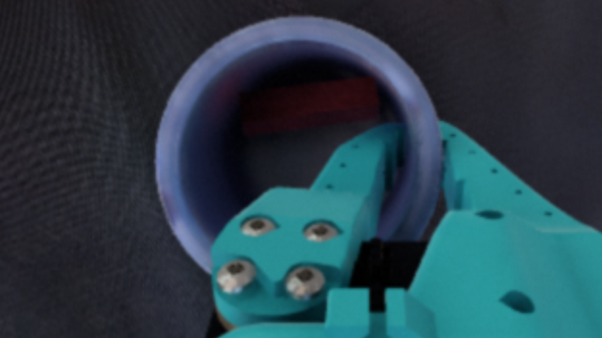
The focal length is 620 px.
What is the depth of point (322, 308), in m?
0.085
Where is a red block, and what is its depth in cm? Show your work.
Location: (262, 112)
Edges: (240, 114), (378, 97)
Size in the image = √((378 - 240)² + (114 - 97)²) = 139 px
Real size ≈ 4.4 cm
Depth = focal length × real size / size in the image = 620 × 4.4 / 139 = 19.6 cm
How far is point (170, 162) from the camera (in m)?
0.143
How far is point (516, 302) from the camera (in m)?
0.083
